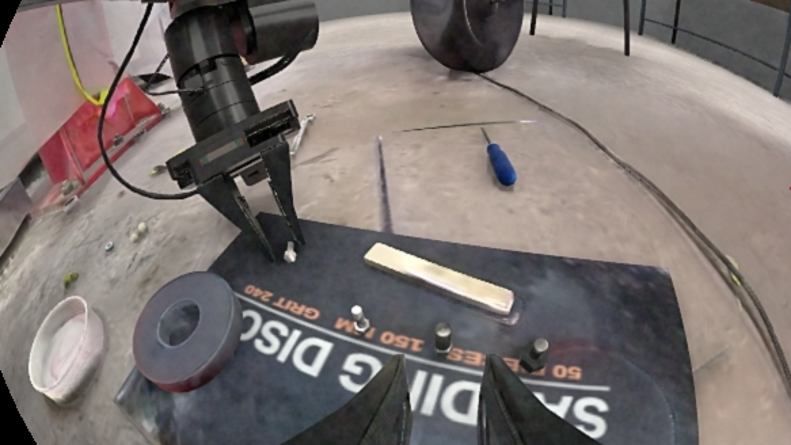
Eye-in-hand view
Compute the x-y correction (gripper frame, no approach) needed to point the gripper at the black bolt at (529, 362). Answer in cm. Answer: The sideways and vertical offset from the gripper's axis to the black bolt at (529, 362) is 4.7 cm to the right and 4.6 cm down.
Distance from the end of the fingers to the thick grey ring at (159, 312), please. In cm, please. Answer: 21.8 cm from the fingertips.
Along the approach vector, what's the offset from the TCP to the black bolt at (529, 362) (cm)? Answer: Approx. 5.0 cm.
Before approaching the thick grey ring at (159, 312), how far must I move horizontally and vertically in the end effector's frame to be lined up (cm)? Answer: Move the gripper 20.5 cm to the left and 4.7 cm down.
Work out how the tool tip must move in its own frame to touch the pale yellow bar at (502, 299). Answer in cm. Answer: Measured from the fingertips in the end effector's frame, the pale yellow bar at (502, 299) lies 3.8 cm to the right, 3.3 cm down and 9.5 cm forward.
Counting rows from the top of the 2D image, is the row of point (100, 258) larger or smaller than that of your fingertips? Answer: The row number is smaller for point (100, 258).
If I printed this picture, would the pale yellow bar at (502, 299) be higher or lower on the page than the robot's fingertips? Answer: The pale yellow bar at (502, 299) is higher in the picture.
